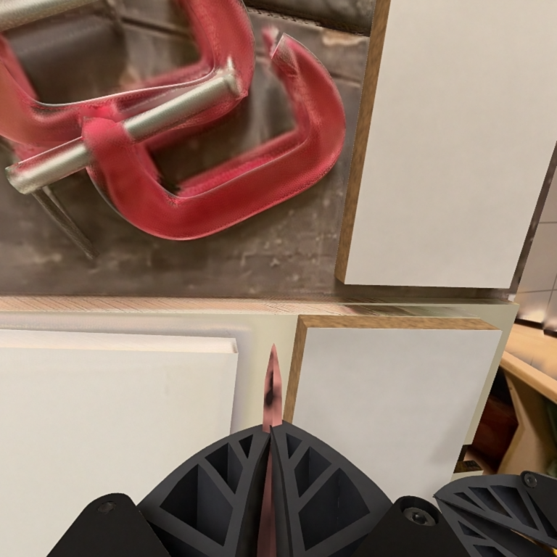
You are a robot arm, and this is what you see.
<question>How far from the tips of my gripper is the red clamp near (168, 219) in centimetres?</question>
<answer>~10.4 cm.</answer>
